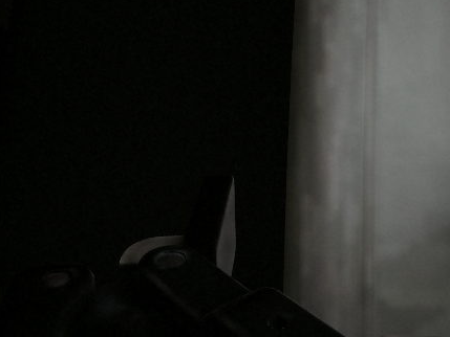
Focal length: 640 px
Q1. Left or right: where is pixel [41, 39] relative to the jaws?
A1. Left.

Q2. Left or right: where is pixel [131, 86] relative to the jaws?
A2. Left.

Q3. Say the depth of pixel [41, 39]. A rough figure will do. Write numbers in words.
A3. Thirty-four centimetres.

